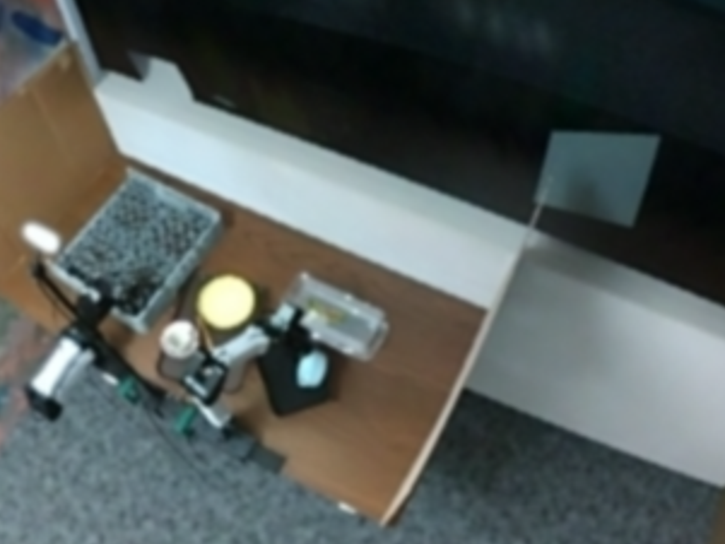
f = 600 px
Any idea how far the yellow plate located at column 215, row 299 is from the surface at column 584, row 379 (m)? 1.36
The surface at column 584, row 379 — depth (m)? 2.12
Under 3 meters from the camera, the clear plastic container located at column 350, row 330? Yes.
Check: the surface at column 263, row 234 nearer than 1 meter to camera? No.
